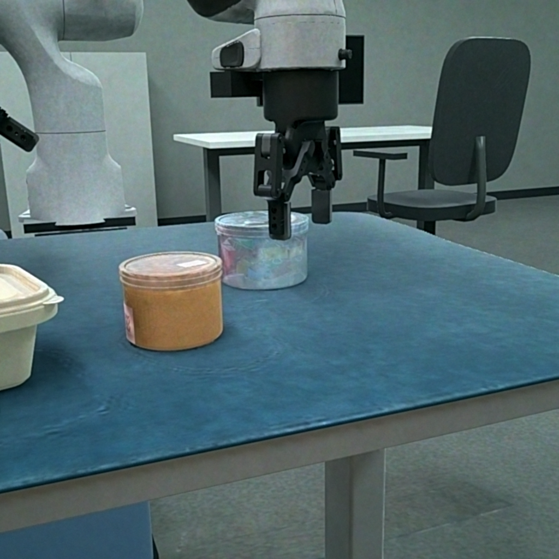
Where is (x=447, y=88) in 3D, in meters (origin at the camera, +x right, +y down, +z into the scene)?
(0.616, -0.702, 2.462)

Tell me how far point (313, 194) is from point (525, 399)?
0.347 metres

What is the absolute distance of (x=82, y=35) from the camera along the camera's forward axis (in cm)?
102.9

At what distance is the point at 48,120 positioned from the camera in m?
1.022

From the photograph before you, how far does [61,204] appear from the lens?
104.5 cm

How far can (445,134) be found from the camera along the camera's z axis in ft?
8.340

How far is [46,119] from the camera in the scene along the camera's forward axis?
1.022 metres

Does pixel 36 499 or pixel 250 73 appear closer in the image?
pixel 36 499

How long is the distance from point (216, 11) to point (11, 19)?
45.0cm

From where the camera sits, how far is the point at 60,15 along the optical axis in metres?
0.986

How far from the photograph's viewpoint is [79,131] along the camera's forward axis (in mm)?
1031

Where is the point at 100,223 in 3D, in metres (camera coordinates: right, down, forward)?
(-0.286, -0.089, 1.068)

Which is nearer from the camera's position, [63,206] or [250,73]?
[250,73]

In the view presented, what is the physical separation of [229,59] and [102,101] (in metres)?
0.471

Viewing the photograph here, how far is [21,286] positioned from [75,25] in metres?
0.650

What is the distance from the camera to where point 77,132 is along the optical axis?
40.54 inches

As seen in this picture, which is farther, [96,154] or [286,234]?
[96,154]

